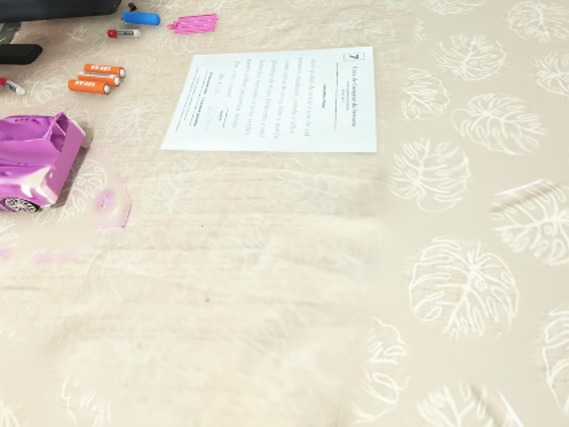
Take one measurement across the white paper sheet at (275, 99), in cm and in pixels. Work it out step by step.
True size ≈ 21.4 cm
Endpoints: (179, 99), (374, 99)
Apparent size = 374 − 179 = 195 px
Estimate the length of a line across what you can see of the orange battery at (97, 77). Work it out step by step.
True size ≈ 5.3 cm
Endpoints: (77, 75), (120, 81)
Apparent size = √((120 − 77)² + (81 − 75)²) = 43 px
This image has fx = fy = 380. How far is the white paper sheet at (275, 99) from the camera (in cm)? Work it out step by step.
Distance = focal length × true size ÷ apparent size = 380 × 21.4 ÷ 195 = 41.7 cm
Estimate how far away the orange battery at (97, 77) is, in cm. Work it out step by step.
Distance = focal length × true size ÷ apparent size = 380 × 5.3 ÷ 43 = 46.8 cm
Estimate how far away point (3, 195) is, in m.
0.340
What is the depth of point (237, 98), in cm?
42.2
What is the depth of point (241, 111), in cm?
41.0
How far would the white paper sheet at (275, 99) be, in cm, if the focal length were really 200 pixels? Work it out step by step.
Distance = focal length × true size ÷ apparent size = 200 × 21.4 ÷ 195 = 21.9 cm
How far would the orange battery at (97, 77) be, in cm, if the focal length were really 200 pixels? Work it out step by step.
Distance = focal length × true size ÷ apparent size = 200 × 5.3 ÷ 43 = 24.7 cm
